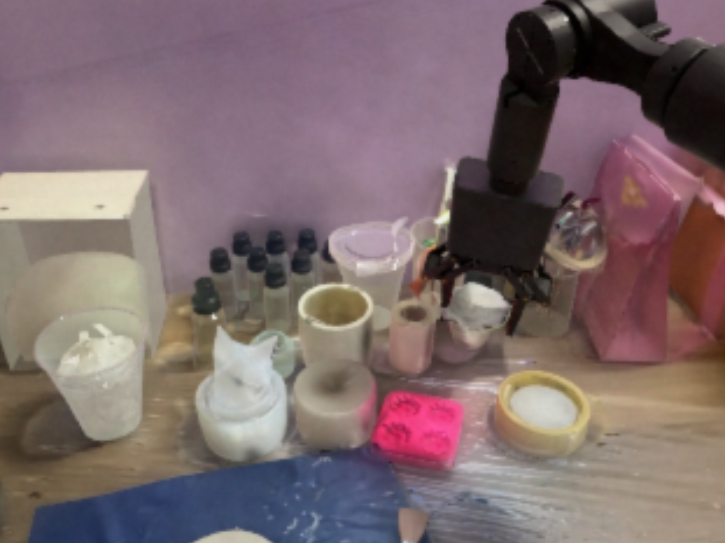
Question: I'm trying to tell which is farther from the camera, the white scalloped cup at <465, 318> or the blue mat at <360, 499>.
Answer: white scalloped cup

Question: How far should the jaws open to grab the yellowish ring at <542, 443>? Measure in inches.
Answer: 3.4

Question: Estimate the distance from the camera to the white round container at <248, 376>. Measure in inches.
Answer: 25.1

